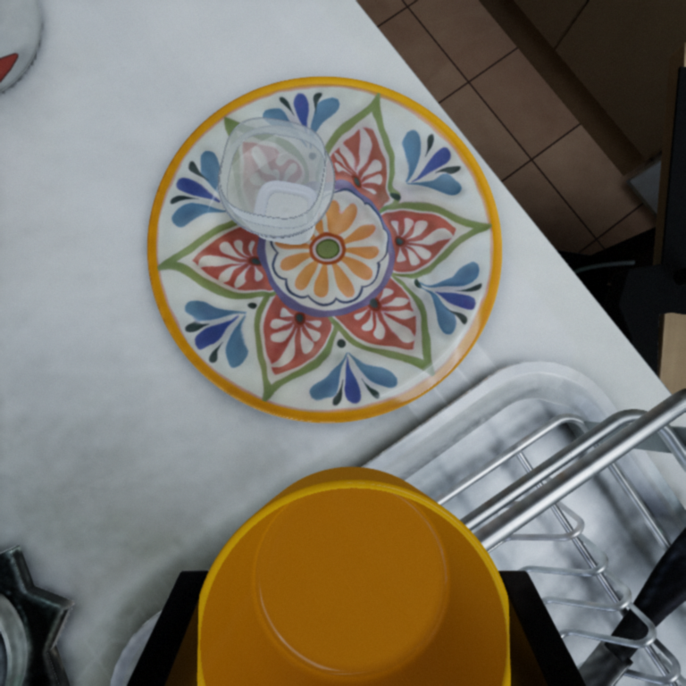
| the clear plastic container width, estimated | 71 mm. |
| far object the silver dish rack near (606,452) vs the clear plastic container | The clear plastic container. |
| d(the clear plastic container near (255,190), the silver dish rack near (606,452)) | 269 mm. |
